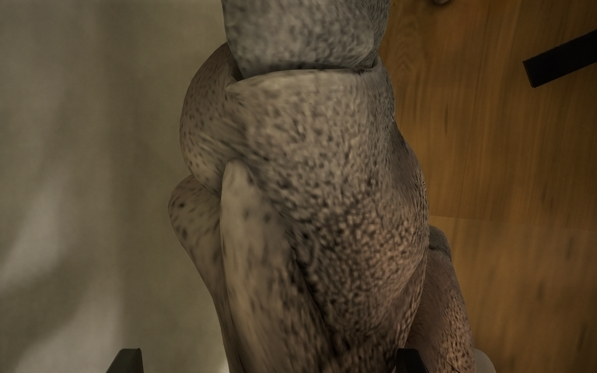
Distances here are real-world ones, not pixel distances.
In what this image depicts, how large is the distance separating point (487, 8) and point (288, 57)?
1.169m

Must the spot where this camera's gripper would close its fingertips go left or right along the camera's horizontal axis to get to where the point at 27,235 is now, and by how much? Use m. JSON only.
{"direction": "left", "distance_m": 0.075}

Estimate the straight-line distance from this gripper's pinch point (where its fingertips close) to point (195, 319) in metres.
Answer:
0.146

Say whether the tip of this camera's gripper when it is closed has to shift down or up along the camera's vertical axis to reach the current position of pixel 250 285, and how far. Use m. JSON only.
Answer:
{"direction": "up", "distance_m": 0.034}

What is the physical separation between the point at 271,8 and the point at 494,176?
4.020 ft

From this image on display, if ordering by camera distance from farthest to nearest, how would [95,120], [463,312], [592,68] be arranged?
[592,68] → [463,312] → [95,120]

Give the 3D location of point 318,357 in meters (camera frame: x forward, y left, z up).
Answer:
(0.130, -0.006, -0.049)

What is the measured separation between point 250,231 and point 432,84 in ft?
3.797

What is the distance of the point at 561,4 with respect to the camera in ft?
3.581

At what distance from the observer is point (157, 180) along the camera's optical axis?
228 mm

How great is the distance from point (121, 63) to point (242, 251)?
0.110m

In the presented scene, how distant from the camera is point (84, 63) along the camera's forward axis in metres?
0.163

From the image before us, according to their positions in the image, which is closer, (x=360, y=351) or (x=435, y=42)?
(x=360, y=351)

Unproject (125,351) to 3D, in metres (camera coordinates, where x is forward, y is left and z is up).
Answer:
(0.149, 0.056, -0.054)

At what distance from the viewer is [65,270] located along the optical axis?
0.163 m

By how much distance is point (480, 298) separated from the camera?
1.317 metres

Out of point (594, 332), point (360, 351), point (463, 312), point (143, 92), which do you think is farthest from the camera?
point (594, 332)

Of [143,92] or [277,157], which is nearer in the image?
[277,157]

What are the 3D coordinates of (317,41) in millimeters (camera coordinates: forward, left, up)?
(122, -5, 39)

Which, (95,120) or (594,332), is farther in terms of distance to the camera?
(594,332)

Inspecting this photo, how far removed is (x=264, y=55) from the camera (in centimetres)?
12.4

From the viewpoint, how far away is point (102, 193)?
18.2cm

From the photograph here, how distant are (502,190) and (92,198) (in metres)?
1.223

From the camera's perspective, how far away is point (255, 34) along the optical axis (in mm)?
121

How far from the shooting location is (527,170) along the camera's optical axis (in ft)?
3.948

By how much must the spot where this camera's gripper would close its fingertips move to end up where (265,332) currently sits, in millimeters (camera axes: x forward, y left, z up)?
(-50, -1, 22)

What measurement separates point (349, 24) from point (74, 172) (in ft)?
0.357
